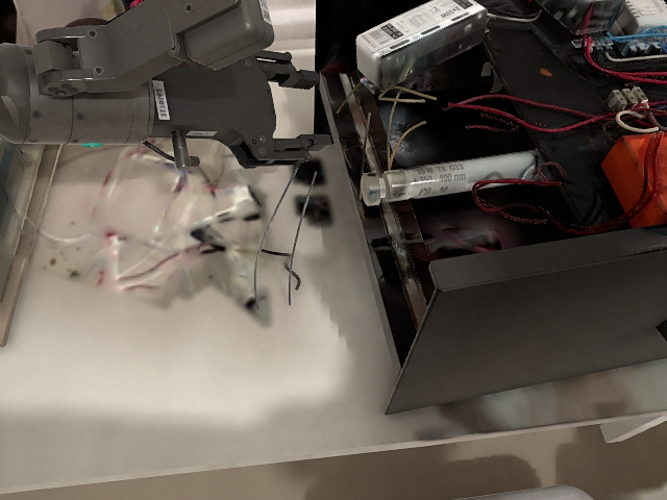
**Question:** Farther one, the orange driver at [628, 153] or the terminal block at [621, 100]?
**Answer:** terminal block

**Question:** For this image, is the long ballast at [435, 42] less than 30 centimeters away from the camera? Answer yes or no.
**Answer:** No

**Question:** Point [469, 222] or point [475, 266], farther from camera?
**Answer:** point [469, 222]

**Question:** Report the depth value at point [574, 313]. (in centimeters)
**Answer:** 37.0

